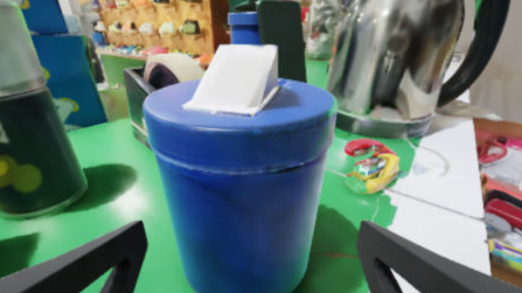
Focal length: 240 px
**Question:** how much do we shift the wrist sideways to center the fingers on the spray can at [35, 178]
(in cm)
**Answer:** 16.0 cm left

**Question:** tcp to the spot at pixel [28, 109] along the approach axis, how far
(in cm)
**Answer:** 8.4 cm

**Question:** How much lateral travel brings the tool tip in line with the spot at pixel [28, 109] in cm?
**Answer:** 15.3 cm left

**Question:** Compared with the jaws, is the spot at pixel [381, 131] on the left or the right?
**Answer:** right

**Question:** For alignment with the spot at pixel [53, 18], how should the TCP move across and up or down in its own frame in cm?
**Answer:** 23.8 cm left, 10.3 cm up

